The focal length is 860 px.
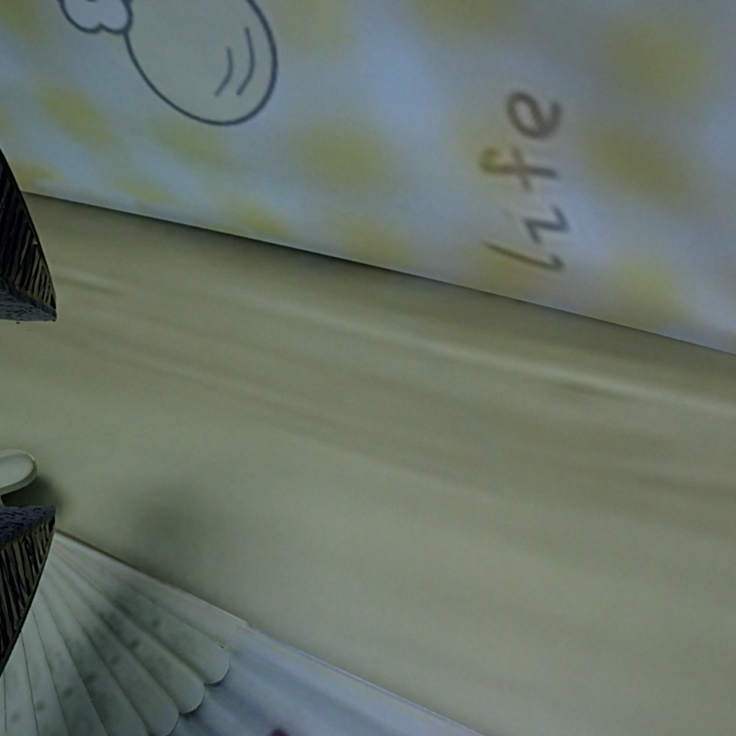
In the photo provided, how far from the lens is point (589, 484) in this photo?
24.4 centimetres

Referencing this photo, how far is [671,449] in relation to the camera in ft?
0.818

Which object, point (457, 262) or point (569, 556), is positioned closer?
point (569, 556)

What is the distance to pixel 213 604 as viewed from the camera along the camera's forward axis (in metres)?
0.228

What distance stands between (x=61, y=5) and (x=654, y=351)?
20.4 centimetres

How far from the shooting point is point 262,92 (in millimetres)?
247

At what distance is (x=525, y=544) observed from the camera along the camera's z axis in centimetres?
23.3

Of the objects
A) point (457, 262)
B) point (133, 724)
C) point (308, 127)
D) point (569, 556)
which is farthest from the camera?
point (457, 262)

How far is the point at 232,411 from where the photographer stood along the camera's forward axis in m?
0.268

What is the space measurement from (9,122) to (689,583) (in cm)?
26.5

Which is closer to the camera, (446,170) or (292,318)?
(446,170)

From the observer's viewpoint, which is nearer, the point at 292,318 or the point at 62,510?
the point at 62,510

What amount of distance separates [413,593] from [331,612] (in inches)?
0.88

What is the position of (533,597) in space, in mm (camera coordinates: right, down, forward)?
(43, 60, 224)

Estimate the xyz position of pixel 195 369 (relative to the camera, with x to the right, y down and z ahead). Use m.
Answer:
(-0.056, 0.001, 0.280)

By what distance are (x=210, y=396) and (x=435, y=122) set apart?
0.356ft

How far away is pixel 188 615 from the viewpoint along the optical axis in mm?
223

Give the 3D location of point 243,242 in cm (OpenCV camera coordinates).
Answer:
(-4.6, -4.6, 31.6)

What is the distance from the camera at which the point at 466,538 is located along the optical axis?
0.236 metres

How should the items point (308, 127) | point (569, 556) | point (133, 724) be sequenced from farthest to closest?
1. point (308, 127)
2. point (569, 556)
3. point (133, 724)

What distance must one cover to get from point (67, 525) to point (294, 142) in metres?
0.130

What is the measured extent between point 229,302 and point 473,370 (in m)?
0.089

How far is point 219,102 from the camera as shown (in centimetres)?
25.3
